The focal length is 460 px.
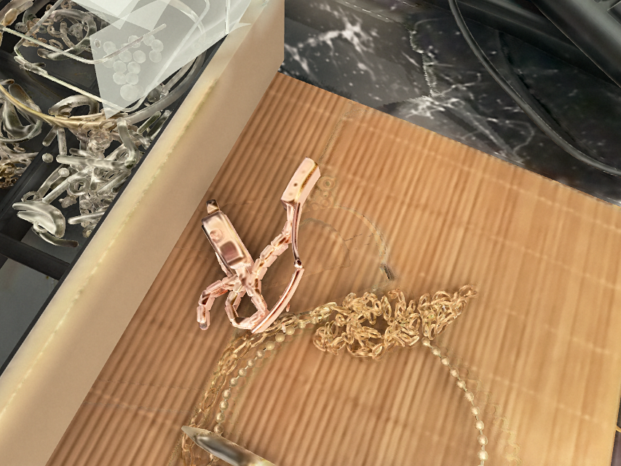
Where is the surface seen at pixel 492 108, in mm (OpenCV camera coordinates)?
(79, -54, 194)

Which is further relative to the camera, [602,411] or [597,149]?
[597,149]

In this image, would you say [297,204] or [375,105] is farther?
[375,105]

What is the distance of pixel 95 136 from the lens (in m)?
0.146

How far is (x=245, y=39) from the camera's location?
0.146 m

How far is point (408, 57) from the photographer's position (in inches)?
7.90

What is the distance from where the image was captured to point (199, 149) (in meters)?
0.148

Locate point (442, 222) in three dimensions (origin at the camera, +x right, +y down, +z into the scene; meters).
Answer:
(0.050, -0.004, 0.172)

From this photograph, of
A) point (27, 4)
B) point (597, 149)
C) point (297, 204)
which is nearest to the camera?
point (297, 204)

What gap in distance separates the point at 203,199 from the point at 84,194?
0.039m

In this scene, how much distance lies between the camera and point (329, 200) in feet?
0.565

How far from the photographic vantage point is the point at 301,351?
0.153 meters

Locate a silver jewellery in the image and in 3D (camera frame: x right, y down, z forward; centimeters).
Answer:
(1,151), at (-10.4, -2.7, 15.8)

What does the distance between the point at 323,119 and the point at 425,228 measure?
60 mm

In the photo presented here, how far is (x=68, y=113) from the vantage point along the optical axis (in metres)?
0.151

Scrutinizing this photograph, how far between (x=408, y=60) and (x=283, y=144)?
0.071 m

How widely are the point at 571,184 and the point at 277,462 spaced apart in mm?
155

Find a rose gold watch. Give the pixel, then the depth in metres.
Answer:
(242,277), 0.143 metres

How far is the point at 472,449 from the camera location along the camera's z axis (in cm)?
14.5

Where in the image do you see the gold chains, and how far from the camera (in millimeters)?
(360, 330), 150 millimeters
